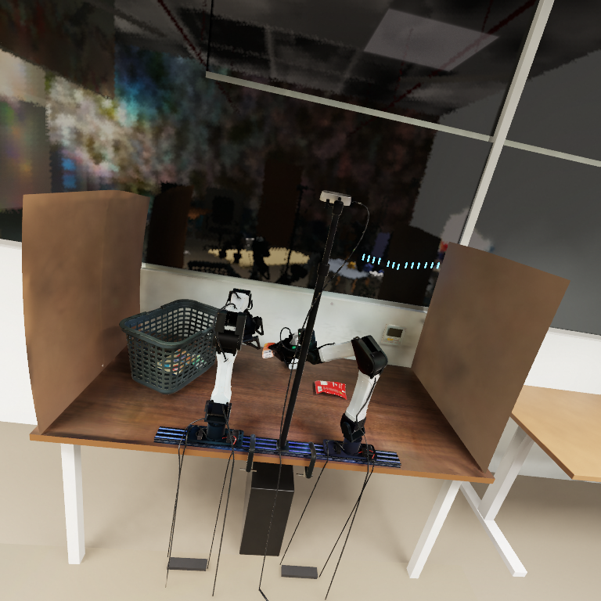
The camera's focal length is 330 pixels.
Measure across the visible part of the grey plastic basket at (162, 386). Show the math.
Real size ≈ 39.5 cm
Edges: (165, 304), (185, 385)
Size in pixels = √((185 − 165)² + (385 − 304)²) = 83 px
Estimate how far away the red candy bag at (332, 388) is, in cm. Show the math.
Real size ≈ 15.8 cm
Edges: (315, 385), (345, 391)
Size in pixels = √((345 − 315)² + (391 − 385)²) = 31 px
Distance from the camera = focal length × real size / size in pixels = 330 × 15.8 / 31 = 168.2 cm
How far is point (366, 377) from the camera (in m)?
1.118
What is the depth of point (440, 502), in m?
1.446
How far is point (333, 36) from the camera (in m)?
1.490
